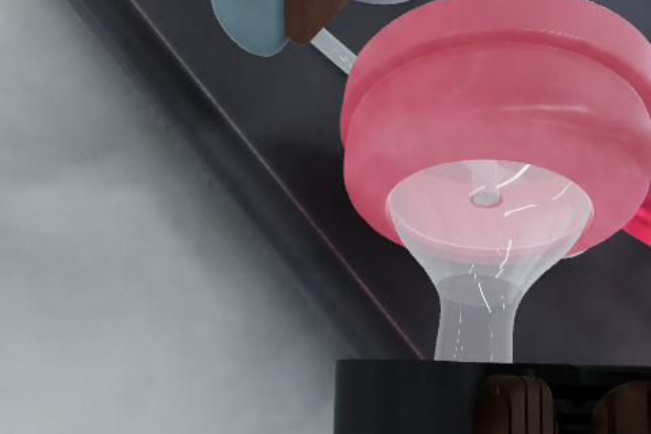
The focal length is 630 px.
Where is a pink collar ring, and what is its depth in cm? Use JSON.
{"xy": [559, 109], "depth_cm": 9.4}
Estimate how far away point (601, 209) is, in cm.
10.9
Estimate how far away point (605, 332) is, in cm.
15.7
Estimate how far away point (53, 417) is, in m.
0.11
